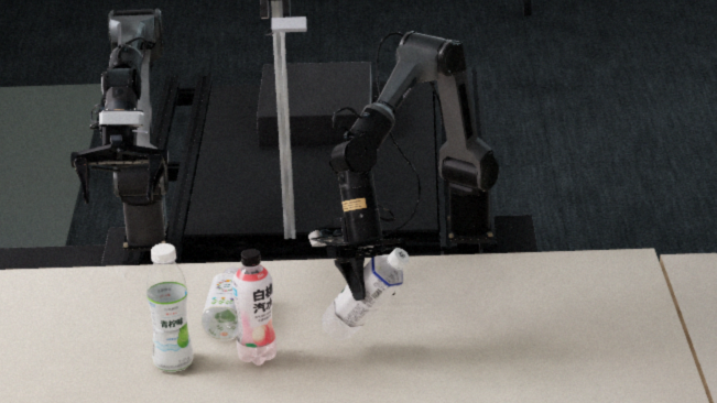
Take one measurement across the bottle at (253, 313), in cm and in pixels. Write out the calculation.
Real size ≈ 5.6 cm
Opposite edges: (238, 314), (271, 312)
Size in the image = sqrt((271 - 238)^2 + (314 - 312)^2) = 33 px
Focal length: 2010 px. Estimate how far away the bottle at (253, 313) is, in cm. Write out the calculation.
Depth = focal length * real size / size in the image = 2010 * 5.6 / 33 = 341.1 cm
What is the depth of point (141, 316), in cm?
352.8
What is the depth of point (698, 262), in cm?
359.3
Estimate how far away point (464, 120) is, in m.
3.534
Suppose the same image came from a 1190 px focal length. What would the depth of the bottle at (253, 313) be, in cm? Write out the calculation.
Depth = focal length * real size / size in the image = 1190 * 5.6 / 33 = 201.9 cm
